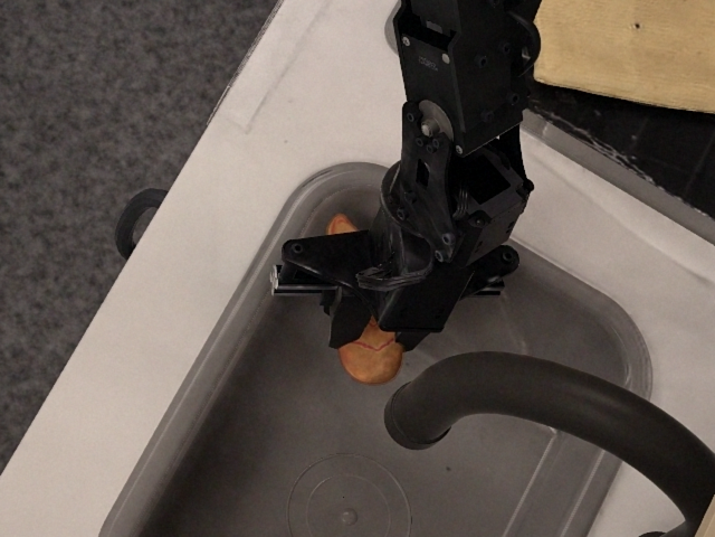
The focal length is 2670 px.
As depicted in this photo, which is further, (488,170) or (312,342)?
(312,342)

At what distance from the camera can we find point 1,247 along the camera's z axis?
179.9cm

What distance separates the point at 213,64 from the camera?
187.7cm

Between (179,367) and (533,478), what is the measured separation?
0.624ft

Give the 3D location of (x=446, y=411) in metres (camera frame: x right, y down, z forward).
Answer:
(0.034, 0.054, 1.018)

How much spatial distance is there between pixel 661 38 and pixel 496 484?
8.60 inches

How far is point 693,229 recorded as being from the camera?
121.1 centimetres

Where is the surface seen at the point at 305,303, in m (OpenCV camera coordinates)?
(-0.024, 0.016, 1.224)

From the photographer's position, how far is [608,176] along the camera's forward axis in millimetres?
1206

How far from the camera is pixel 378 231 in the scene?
3.574ft

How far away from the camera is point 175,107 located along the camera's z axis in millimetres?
1860

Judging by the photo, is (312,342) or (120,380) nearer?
(120,380)

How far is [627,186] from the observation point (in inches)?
47.52

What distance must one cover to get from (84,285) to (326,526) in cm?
64.2

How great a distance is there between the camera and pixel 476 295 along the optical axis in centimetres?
113.4

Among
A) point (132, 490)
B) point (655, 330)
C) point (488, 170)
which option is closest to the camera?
point (488, 170)

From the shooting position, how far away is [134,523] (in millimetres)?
1103

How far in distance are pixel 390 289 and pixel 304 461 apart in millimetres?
173

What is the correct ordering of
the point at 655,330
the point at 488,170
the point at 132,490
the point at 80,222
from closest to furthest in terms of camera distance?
the point at 488,170
the point at 132,490
the point at 655,330
the point at 80,222

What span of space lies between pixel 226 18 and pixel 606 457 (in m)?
0.797

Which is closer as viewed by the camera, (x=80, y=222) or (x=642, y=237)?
(x=642, y=237)

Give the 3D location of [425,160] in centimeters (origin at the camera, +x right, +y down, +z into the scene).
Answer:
(2.6, -4.1, 102.0)

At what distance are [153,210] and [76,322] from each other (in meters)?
0.098
